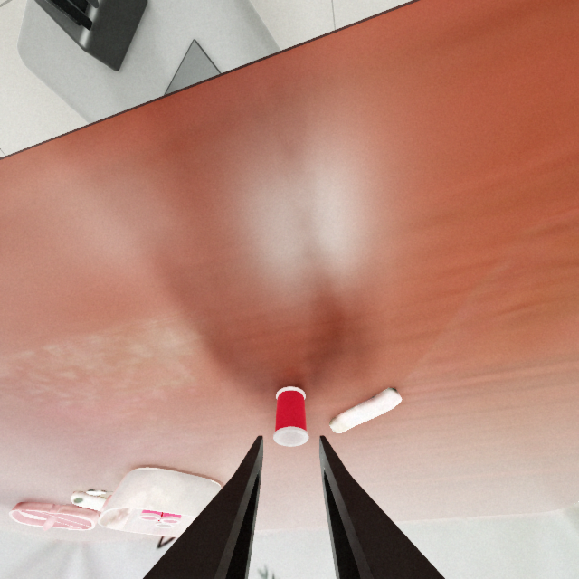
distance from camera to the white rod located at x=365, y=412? 14.3 cm
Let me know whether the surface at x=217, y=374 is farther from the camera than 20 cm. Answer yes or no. No
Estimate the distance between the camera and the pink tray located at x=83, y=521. 31.0 cm
